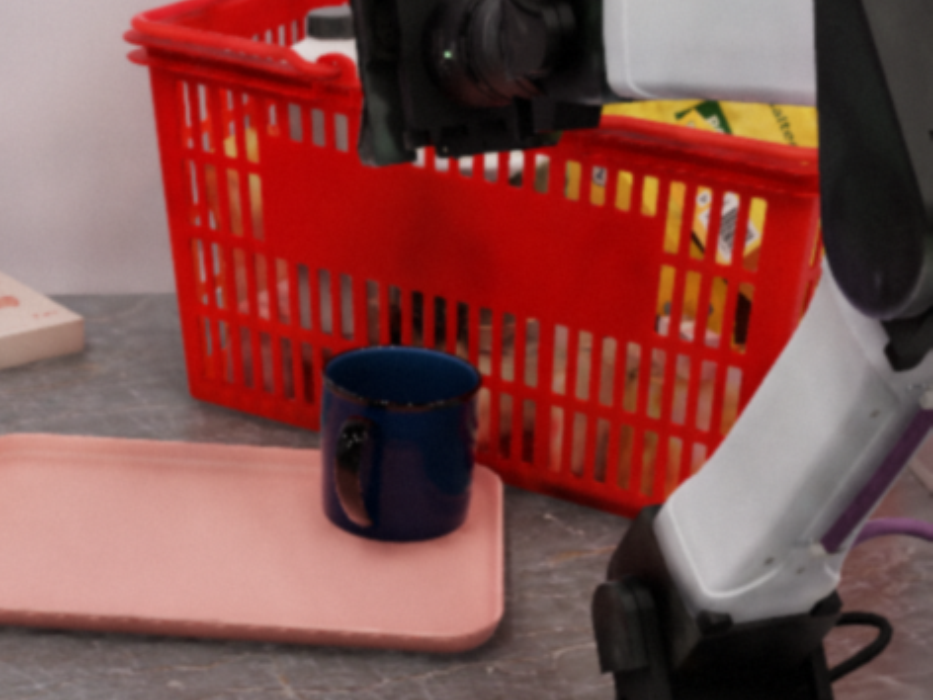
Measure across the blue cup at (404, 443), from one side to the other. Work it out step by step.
Real span ≈ 8.5 cm
Opposite edges: (320, 443), (476, 443)
Span in pixels = 476 - 320 = 156 px
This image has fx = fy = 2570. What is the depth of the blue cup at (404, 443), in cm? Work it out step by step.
Distance = focal length × real span / span in pixels = 2570 × 8.5 / 156 = 140.0 cm
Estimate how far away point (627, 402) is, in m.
1.454
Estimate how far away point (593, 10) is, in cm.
104.8
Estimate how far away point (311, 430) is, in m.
1.551
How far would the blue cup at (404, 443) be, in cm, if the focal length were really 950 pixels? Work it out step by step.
Distance = focal length × real span / span in pixels = 950 × 8.5 / 156 = 51.8 cm
